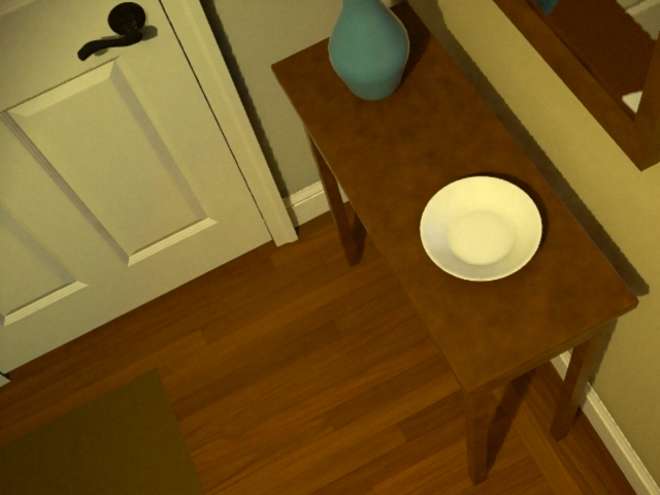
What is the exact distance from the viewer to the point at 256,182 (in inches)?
73.94

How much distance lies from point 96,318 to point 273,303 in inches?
18.00

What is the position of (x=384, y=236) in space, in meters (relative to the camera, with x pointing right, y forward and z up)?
(0.084, 1.232, 0.017)

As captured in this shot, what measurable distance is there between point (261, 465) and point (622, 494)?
810mm

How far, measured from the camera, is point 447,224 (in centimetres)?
121.2

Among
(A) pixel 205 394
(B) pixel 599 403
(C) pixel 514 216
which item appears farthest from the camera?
(A) pixel 205 394

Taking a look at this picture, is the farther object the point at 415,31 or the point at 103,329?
the point at 103,329

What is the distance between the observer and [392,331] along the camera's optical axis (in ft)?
6.489

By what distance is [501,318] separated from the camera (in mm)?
1138

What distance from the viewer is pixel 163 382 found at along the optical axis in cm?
201.6

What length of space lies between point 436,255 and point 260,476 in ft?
3.041

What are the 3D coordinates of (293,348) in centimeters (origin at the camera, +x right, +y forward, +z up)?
(-9.2, 200.1, -25.4)

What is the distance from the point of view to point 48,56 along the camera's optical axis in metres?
1.357

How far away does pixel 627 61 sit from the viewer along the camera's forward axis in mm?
873

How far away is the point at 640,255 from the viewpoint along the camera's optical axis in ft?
3.850

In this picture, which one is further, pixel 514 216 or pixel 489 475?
pixel 489 475

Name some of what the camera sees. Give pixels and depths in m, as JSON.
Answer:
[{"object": "dish", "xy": [474, 227], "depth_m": 1.206}, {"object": "vase", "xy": [380, 55], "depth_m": 1.232}]

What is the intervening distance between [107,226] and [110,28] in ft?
1.831
